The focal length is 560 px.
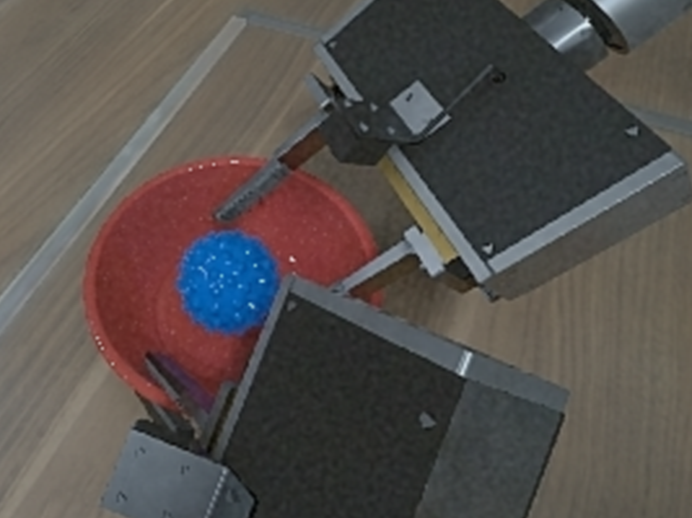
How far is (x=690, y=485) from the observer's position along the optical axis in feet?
1.154

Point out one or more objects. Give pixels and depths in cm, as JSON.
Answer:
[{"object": "blue spiky ball", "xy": [239, 288], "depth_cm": 30.1}]

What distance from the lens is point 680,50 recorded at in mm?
550

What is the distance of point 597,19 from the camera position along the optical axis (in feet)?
0.849

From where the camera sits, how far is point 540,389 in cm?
16.5

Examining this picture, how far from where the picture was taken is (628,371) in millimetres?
380

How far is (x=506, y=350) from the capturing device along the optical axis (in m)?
0.373

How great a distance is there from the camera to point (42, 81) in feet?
1.418
